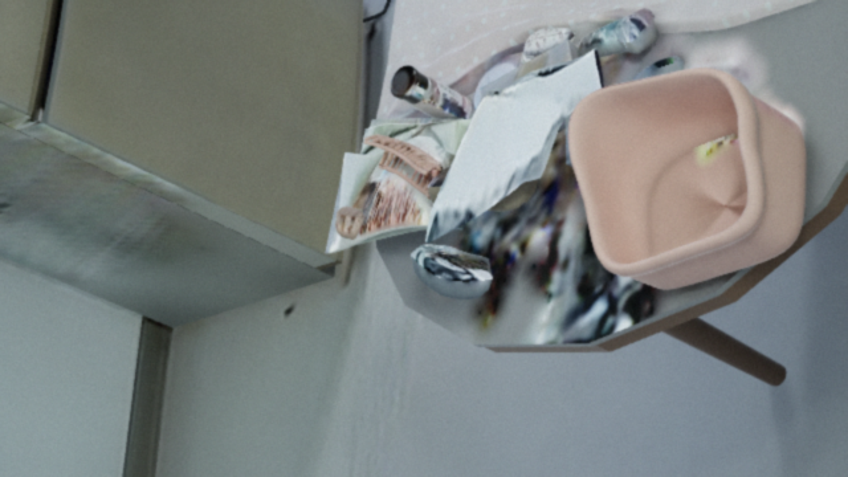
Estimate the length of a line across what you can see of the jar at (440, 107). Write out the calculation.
True span ≈ 4.0 cm
Edge pixels: (435, 117), (451, 89)
Span in pixels = √((451 − 435)² + (117 − 89)²) = 32 px
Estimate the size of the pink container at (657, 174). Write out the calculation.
True span ≈ 24.8 cm
Edge pixels: (584, 201), (805, 146)
Span in pixels = √((805 − 584)² + (201 − 146)²) = 228 px
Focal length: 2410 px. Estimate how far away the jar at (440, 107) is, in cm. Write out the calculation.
Distance = focal length × true span / span in pixels = 2410 × 4.0 / 32 = 301.2 cm
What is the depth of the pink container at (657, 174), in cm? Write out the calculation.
Distance = focal length × true span / span in pixels = 2410 × 24.8 / 228 = 262.1 cm
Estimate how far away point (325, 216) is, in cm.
419.6
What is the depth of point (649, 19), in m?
2.835
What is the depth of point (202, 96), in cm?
402.9
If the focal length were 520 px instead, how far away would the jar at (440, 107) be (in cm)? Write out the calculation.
Distance = focal length × true span / span in pixels = 520 × 4.0 / 32 = 65.0 cm
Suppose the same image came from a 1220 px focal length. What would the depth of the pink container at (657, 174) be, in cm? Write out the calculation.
Distance = focal length × true span / span in pixels = 1220 × 24.8 / 228 = 132.7 cm
